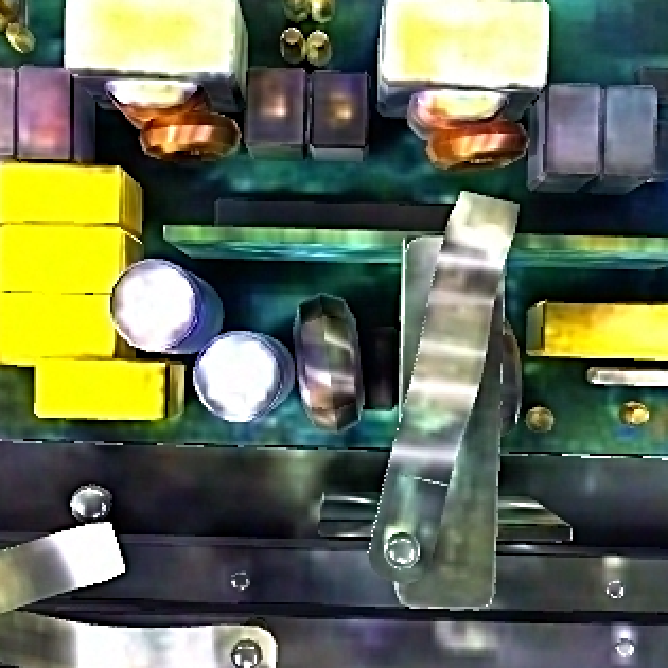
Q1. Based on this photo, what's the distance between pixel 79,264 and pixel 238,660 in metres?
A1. 0.088

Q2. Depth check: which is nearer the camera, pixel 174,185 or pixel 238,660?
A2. pixel 238,660

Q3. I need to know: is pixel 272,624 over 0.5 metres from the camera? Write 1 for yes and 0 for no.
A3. 0

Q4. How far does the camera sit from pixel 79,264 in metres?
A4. 0.221

